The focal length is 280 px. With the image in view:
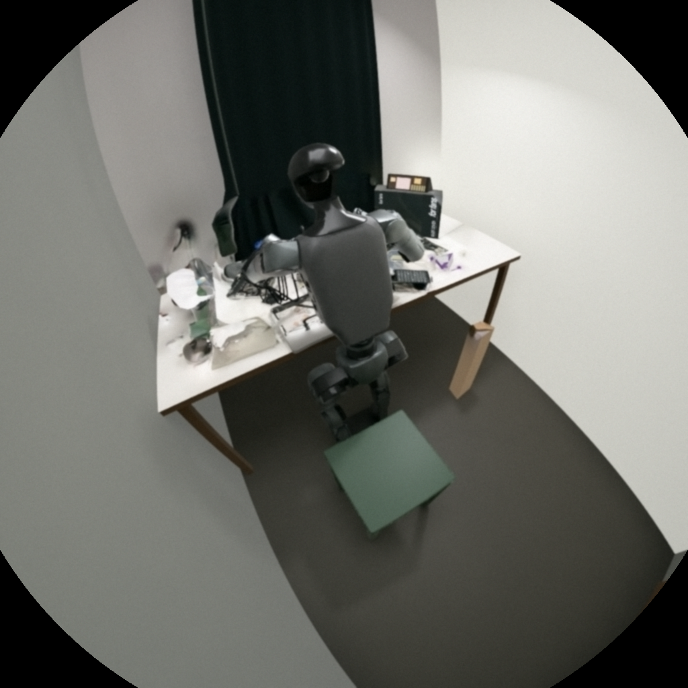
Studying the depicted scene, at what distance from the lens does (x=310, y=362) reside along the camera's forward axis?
5.768ft

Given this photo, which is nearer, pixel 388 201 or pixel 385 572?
pixel 385 572

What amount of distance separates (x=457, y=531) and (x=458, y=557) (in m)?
0.132

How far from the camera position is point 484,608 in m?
0.687

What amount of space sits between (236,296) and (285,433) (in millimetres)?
788

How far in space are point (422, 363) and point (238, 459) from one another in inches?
46.57

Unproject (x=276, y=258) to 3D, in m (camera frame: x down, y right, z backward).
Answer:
(-0.185, -0.145, -0.564)

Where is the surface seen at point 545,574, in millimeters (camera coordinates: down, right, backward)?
(1074, 939, -715)

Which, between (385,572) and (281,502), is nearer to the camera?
(385,572)

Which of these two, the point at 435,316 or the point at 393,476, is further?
the point at 435,316

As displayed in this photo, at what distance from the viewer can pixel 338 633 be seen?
0.696 metres

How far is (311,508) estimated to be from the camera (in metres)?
1.131

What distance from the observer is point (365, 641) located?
66.2 cm

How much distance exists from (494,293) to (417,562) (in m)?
1.414

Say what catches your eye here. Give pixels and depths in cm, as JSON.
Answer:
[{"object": "stool", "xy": [397, 480], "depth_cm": 78.3}, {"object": "crumpled white sheet", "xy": [236, 326], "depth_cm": 83.3}, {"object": "black screwdriver bit case", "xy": [411, 284], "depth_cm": 95.5}]

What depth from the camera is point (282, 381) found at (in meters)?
1.667

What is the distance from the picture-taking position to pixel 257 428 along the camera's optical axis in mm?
1448

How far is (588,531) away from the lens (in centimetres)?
77.8
